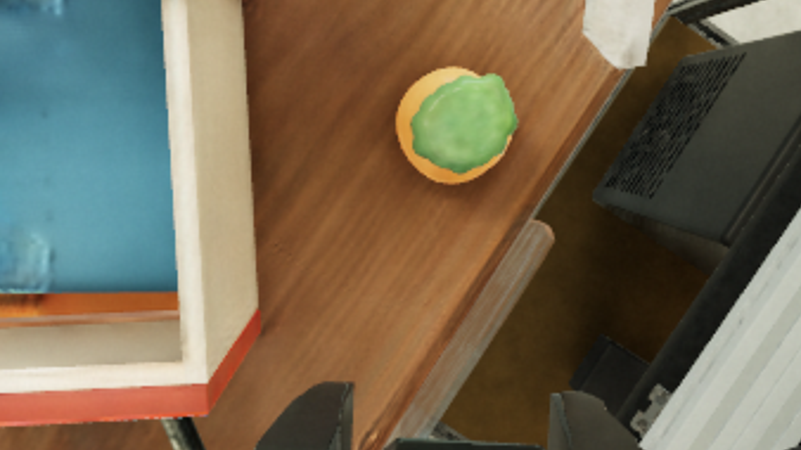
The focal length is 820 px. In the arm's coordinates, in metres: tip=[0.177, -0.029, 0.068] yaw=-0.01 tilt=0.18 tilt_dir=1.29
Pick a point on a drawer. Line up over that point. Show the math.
Drawer: pixel (212, 278)
Spot straight below the gripper: (428, 345)
Error right in the picture ≈ -0.059 m
Error up in the picture ≈ 0.038 m
Picture right, in the arm's axes = (cos(yaw), sin(yaw)) = (cos(-0.01), sin(-0.01)) = (1.000, -0.010)
Picture up, in the arm's axes = (-sin(yaw), cos(yaw)) = (0.010, 1.000)
Move = error right × picture right + error up × picture up = -0.059 × (1.000, -0.010) + 0.038 × (0.010, 1.000) = (-0.059, 0.039) m
Goal = tip + move = (0.177, -0.029) + (-0.059, 0.039) = (0.118, 0.010) m
Length of the move = √((-0.059)² + 0.039²) = 0.071 m
Lined up before moving (within 0.02 m)? 0.071 ≥ 0.02, so no
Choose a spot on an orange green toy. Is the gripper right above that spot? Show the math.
Orange green toy: pixel (439, 110)
Spot straight below the gripper: (428, 345)
Error right in the picture ≈ 0.001 m
Error up in the picture ≈ 0.081 m
Picture right, in the arm's axes = (cos(yaw), sin(yaw)) = (cos(-0.01), sin(-0.01)) = (1.000, -0.010)
Picture up, in the arm's axes = (-sin(yaw), cos(yaw)) = (0.010, 1.000)
Move = error right × picture right + error up × picture up = 0.001 × (1.000, -0.010) + 0.081 × (0.010, 1.000) = (0.002, 0.081) m
Goal = tip + move = (0.177, -0.029) + (0.002, 0.081) = (0.179, 0.052) m
Length of the move = √(0.002² + 0.081²) = 0.081 m
Lined up (within 0.02 m)? 0.081 ≥ 0.02, so no
